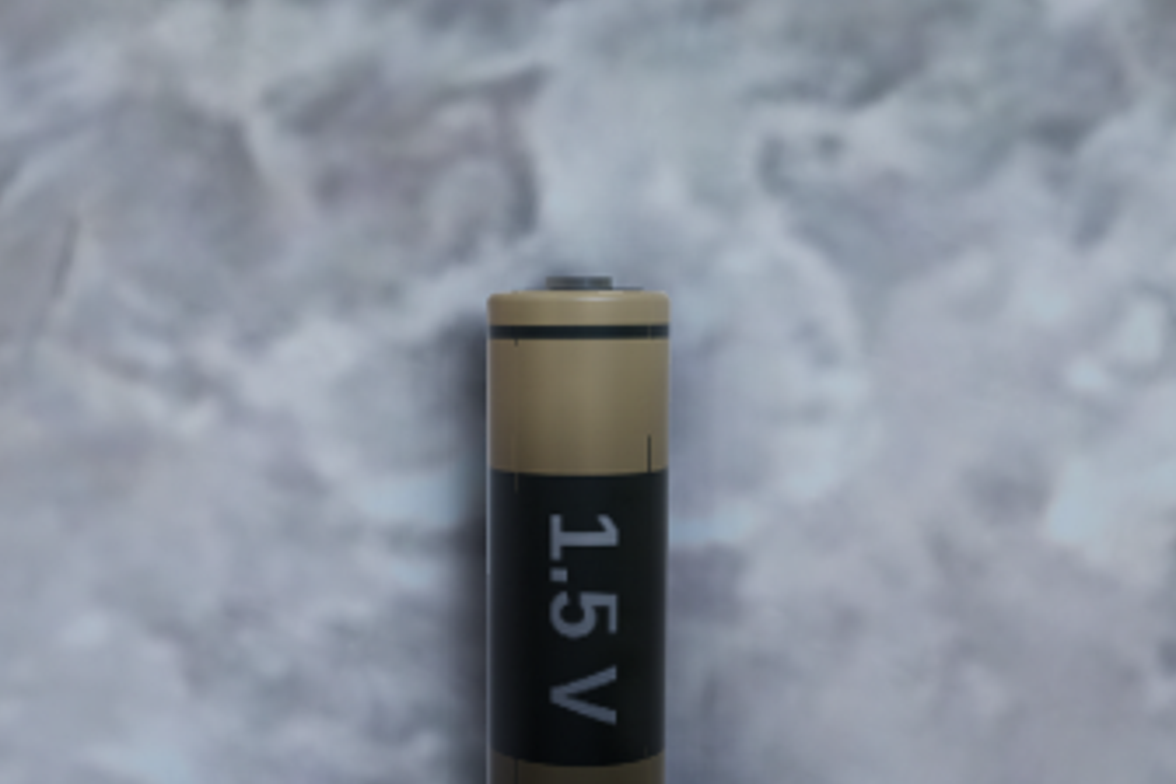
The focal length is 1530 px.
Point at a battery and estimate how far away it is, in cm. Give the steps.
Location: (610, 421)
Edges: (487, 607), (668, 607)
Span in pixels = 668 - 487 = 181 px
Physical span ~ 1.4 cm
Depth = focal length * physical span / span in pixels = 1530 * 1.4 / 181 = 11.8 cm
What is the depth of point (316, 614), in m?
0.129
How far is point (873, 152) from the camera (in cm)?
12.4
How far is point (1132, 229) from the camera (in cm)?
12.5
